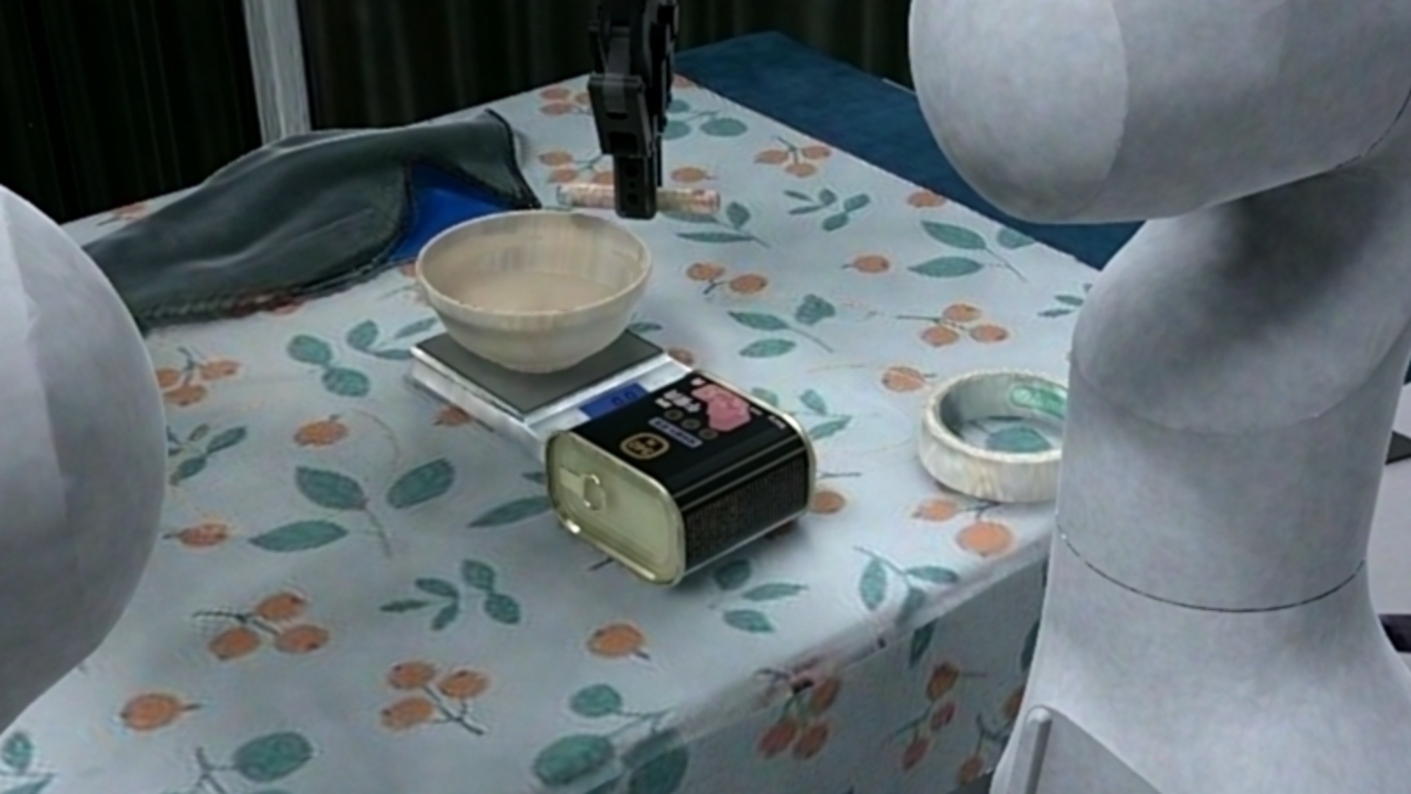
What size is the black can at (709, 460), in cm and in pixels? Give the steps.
True size ≈ 12.1 cm
Edge pixels: (568, 531), (795, 418)
Apparent size = sqrt((795 - 568)^2 + (531 - 418)^2) = 254 px
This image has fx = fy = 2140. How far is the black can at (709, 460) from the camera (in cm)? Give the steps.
Distance = focal length * true size / apparent size = 2140 * 12.1 / 254 = 101.9 cm
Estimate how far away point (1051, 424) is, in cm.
111.6
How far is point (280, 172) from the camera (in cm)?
127.1
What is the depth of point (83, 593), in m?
0.392
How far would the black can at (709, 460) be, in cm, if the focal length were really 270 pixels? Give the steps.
Distance = focal length * true size / apparent size = 270 * 12.1 / 254 = 12.9 cm
